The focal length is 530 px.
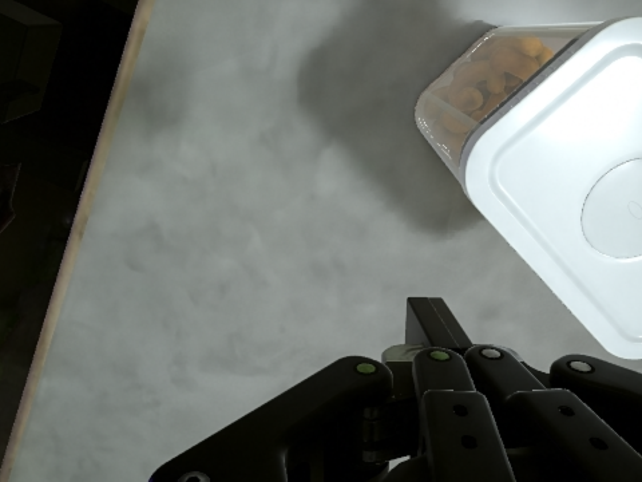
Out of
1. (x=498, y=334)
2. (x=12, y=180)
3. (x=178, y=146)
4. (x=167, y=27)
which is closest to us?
(x=167, y=27)

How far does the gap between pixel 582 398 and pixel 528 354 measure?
0.390 meters

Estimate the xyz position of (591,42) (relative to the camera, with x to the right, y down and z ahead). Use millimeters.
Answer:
(111, -81, 219)

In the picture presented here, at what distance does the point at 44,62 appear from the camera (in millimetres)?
937

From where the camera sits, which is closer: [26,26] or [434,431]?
[434,431]

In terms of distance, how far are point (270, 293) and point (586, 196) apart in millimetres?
265

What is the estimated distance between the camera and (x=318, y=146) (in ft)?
1.302

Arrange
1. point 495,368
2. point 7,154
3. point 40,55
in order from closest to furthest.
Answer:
1. point 495,368
2. point 40,55
3. point 7,154

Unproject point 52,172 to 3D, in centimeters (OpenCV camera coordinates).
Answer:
(-53.7, -13.8, 106.2)

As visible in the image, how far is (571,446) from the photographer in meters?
0.086

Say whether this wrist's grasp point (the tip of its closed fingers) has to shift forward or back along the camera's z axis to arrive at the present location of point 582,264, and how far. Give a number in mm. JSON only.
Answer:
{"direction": "forward", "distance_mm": 90}

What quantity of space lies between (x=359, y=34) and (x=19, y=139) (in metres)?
0.910

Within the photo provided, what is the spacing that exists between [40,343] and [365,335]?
0.281m

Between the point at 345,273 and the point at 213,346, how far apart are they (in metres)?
0.134

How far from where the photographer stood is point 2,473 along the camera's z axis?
516 millimetres

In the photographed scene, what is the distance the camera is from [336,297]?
44.8 centimetres

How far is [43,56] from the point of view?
3.028ft

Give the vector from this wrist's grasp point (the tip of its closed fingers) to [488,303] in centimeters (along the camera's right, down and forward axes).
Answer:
(10.9, 2.6, 28.3)

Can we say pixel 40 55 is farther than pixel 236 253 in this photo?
Yes

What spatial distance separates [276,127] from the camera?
1.281 ft

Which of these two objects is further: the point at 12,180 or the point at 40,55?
the point at 40,55

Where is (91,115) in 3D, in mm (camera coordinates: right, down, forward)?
(-485, -264, 1122)

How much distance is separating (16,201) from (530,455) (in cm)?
131.9

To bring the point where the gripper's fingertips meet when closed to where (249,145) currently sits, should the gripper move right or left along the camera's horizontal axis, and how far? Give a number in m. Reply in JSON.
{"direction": "left", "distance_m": 0.087}

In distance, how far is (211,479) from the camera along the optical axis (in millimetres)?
84

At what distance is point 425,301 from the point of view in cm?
16.4

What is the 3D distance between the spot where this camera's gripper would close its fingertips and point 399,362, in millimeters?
41
